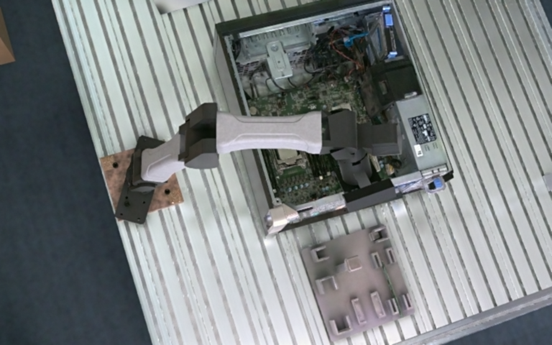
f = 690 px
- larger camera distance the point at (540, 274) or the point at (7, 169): point at (7, 169)
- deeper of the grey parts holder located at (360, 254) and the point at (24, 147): point at (24, 147)
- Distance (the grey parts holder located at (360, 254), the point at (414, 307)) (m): 0.17
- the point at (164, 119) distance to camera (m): 1.64
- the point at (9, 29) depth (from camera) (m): 2.50
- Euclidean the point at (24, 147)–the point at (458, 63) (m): 1.50
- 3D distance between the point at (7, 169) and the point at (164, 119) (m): 1.01
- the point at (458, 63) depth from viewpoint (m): 1.76
